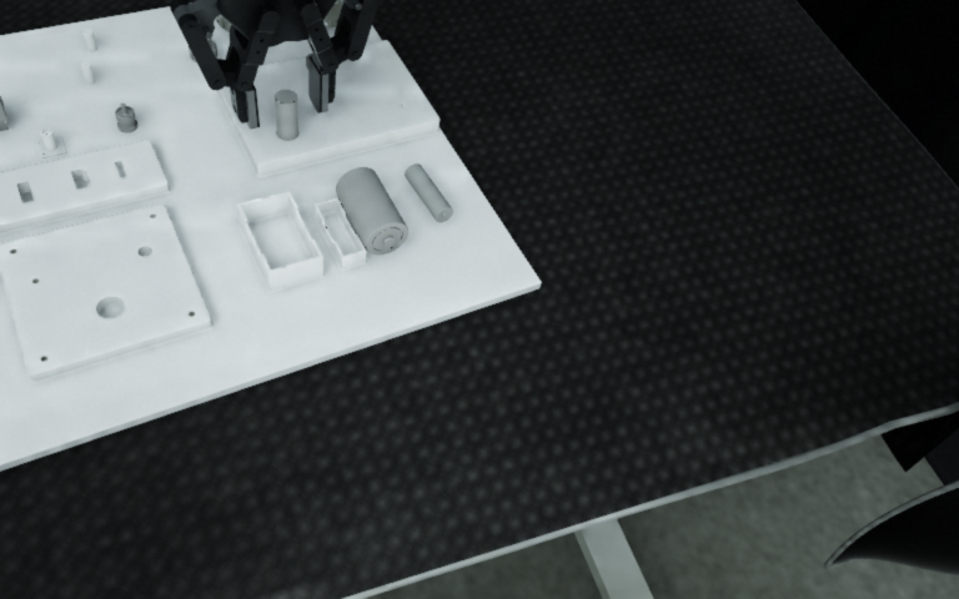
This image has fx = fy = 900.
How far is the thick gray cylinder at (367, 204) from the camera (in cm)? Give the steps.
Real size: about 6.5 cm
Opposite edges: (349, 171), (393, 250)
Size in pixels = sqrt((393 - 349)^2 + (250 - 171)^2) = 90 px
Depth = focal length * real size / size in pixels = 900 * 6.5 / 90 = 65.0 cm
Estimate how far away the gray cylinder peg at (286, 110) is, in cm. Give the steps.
Real size: about 3.9 cm
Opposite edges: (285, 89), (288, 140)
Size in pixels = sqrt((288 - 285)^2 + (140 - 89)^2) = 51 px
Depth = focal length * real size / size in pixels = 900 * 3.9 / 51 = 68.8 cm
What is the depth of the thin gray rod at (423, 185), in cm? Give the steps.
Real size: about 5.1 cm
Opposite edges: (409, 166), (447, 219)
Size in pixels = sqrt((447 - 409)^2 + (219 - 166)^2) = 65 px
Depth = focal length * real size / size in pixels = 900 * 5.1 / 65 = 70.6 cm
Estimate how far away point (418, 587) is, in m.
1.303
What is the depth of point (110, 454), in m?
0.531
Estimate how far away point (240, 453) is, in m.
0.543
